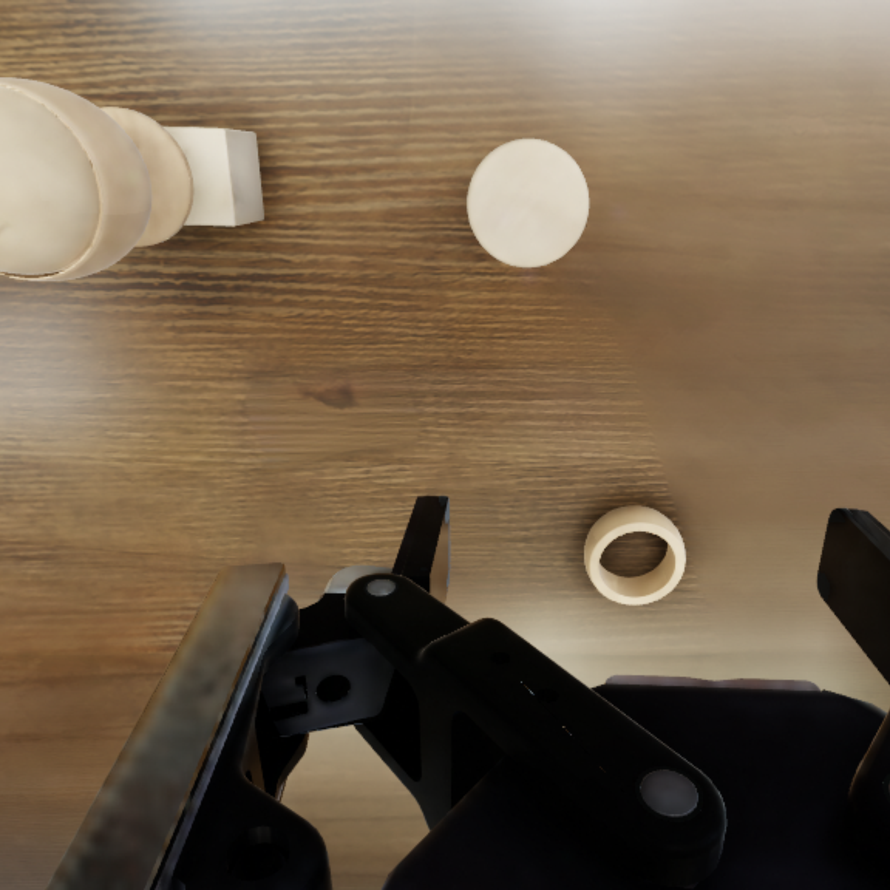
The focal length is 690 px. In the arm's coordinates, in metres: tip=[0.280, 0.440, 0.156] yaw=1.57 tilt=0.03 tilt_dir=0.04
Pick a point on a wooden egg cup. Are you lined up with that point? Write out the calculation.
Wooden egg cup: pixel (135, 201)
Spot straight below the gripper: (583, 380)
Error right in the image ≈ -0.128 m
Error up in the image ≈ 0.066 m
Image right, in the arm's axes = (cos(yaw), sin(yaw)) = (cos(1.57), sin(1.57)) = (0.001, 1.000)
Image up, in the arm's axes = (-sin(yaw), cos(yaw)) = (-1.000, 0.001)
Move = error right * image right + error up * image up = -0.128 * (0.001, 1.000) + 0.066 * (-1.000, 0.001) = (-0.066, -0.128) m
Goal = tip + move = (0.280, 0.440) + (-0.066, -0.128) = (0.214, 0.312) m
Distance to move = sqrt((-0.066)^2 + (-0.128)^2) = 0.144 m
Lined up (within 0.02 m)? 0.144 >= 0.02, so no
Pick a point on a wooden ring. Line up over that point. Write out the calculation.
Wooden ring: pixel (606, 532)
Spot straight below the gripper: (583, 380)
Error right in the image ≈ 0.013 m
Error up in the image ≈ -0.060 m
Image right, in the arm's axes = (cos(yaw), sin(yaw)) = (cos(1.57), sin(1.57)) = (0.001, 1.000)
Image up, in the arm's axes = (-sin(yaw), cos(yaw)) = (-1.000, 0.001)
Move = error right * image right + error up * image up = 0.013 * (0.001, 1.000) + (-0.060) * (-1.000, 0.001) = (0.060, 0.013) m
Goal = tip + move = (0.280, 0.440) + (0.060, 0.013) = (0.340, 0.453) m
Distance to move = sqrt(0.060^2 + 0.013^2) = 0.061 m
Lined up already (within 0.02 m)? 0.061 >= 0.02, so no
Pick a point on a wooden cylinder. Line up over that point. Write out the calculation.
Wooden cylinder: pixel (521, 209)
Spot straight below the gripper: (583, 380)
Error right in the image ≈ -0.028 m
Error up in the image ≈ 0.068 m
Image right, in the arm's axes = (cos(yaw), sin(yaw)) = (cos(1.57), sin(1.57)) = (0.001, 1.000)
Image up, in the arm's axes = (-sin(yaw), cos(yaw)) = (-1.000, 0.001)
Move = error right * image right + error up * image up = -0.028 * (0.001, 1.000) + 0.068 * (-1.000, 0.001) = (-0.068, -0.028) m
Goal = tip + move = (0.280, 0.440) + (-0.068, -0.028) = (0.212, 0.412) m
Distance to move = sqrt((-0.068)^2 + (-0.028)^2) = 0.074 m
Lined up already (within 0.02 m)? 0.074 >= 0.02, so no
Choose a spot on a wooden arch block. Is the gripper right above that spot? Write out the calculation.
Wooden arch block: pixel (229, 192)
Spot straight below the gripper: (583, 380)
Error right in the image ≈ -0.121 m
Error up in the image ≈ 0.067 m
Image right, in the arm's axes = (cos(yaw), sin(yaw)) = (cos(1.57), sin(1.57)) = (0.001, 1.000)
Image up, in the arm's axes = (-sin(yaw), cos(yaw)) = (-1.000, 0.001)
Move = error right * image right + error up * image up = -0.121 * (0.001, 1.000) + 0.067 * (-1.000, 0.001) = (-0.067, -0.121) m
Goal = tip + move = (0.280, 0.440) + (-0.067, -0.121) = (0.213, 0.319) m
Distance to move = sqrt((-0.067)^2 + (-0.121)^2) = 0.138 m
Lined up (within 0.02 m)? 0.138 >= 0.02, so no
